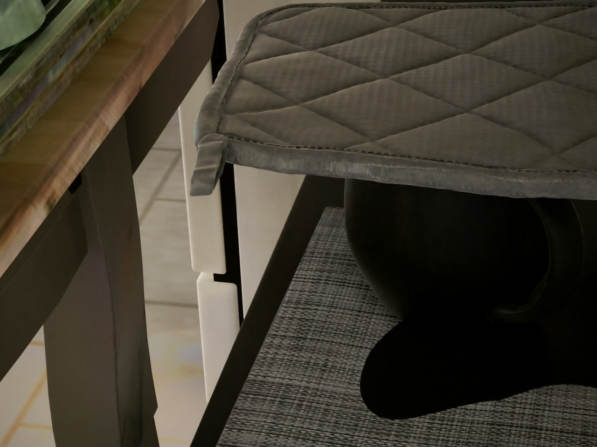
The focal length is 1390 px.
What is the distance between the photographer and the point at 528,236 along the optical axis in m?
0.634

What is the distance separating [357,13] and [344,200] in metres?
0.109

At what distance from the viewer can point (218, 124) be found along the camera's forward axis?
1.887ft

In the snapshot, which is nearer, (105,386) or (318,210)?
(318,210)

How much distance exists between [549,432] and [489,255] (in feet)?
0.273

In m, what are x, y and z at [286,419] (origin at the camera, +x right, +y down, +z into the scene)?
(-0.005, 0.087, 0.618)

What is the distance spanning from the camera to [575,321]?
678 millimetres

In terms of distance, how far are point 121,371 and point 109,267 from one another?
0.095 m

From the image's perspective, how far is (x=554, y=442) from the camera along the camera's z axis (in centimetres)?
59.7

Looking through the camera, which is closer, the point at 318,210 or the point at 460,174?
the point at 460,174

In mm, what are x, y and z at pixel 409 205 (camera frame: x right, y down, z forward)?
(50, -8, 623)

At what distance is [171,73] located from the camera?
44.98 inches

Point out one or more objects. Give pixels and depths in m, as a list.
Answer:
- grey quilted pot holder [444,110]: 0.599 m

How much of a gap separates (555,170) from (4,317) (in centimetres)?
43.0

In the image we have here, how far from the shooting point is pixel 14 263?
34.15 inches

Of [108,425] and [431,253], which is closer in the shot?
[431,253]

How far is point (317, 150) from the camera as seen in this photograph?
558mm

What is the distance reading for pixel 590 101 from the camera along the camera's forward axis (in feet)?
1.976
